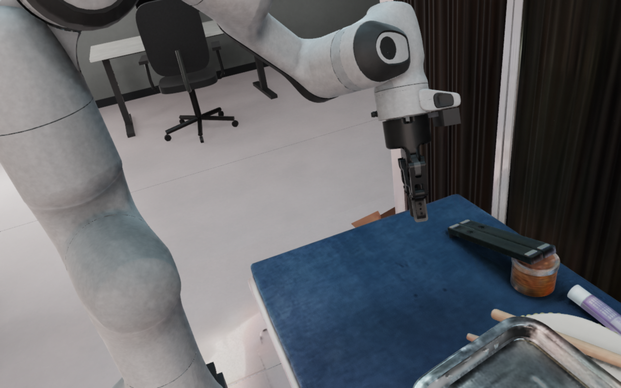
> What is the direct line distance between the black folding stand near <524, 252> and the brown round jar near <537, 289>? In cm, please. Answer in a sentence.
That's roughly 7.8 cm.
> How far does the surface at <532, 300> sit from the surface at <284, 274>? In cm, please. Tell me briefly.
Straight line: 50.9 cm.
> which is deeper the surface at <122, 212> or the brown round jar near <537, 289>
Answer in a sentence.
It would be the brown round jar near <537, 289>.
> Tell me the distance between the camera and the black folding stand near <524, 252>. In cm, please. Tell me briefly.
Estimated at 84.0 cm.
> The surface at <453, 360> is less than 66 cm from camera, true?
yes
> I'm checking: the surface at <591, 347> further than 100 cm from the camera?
no
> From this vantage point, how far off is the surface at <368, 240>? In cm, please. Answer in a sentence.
The camera is 109.5 cm from the surface at <368, 240>.
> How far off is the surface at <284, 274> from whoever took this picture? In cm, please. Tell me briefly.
Maybe 103.1 cm.
